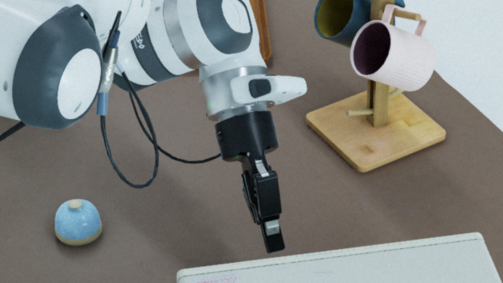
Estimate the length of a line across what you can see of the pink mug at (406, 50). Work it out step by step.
Real size ~ 11.8 cm
Edge pixels: (356, 33), (435, 60)
Apparent size = sqrt((435 - 356)**2 + (60 - 33)**2) = 83 px
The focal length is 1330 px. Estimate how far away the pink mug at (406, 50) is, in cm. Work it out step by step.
Depth = focal length * real size / apparent size = 1330 * 11.8 / 83 = 189.1 cm
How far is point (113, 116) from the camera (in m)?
2.046
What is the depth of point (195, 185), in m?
1.927
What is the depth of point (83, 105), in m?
1.239
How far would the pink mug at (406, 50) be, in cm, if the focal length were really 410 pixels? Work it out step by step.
Depth = focal length * real size / apparent size = 410 * 11.8 / 83 = 58.3 cm
